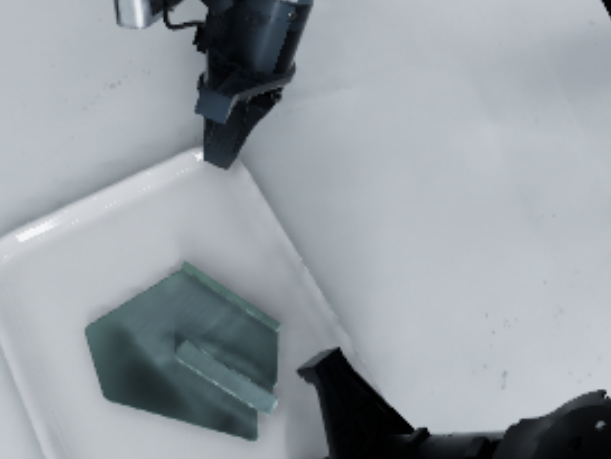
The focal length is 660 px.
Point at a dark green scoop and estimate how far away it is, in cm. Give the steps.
Pixel: (177, 321)
Edge pixels: (98, 318), (277, 368)
Span in the image = √((277 - 98)² + (368 - 318)²) = 186 px
Actual span ≈ 12.6 cm
Depth = focal length · actual span / span in the image = 660 · 12.6 / 186 = 44.7 cm
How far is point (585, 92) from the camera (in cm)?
62.2
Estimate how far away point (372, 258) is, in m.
0.515
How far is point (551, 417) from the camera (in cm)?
26.9
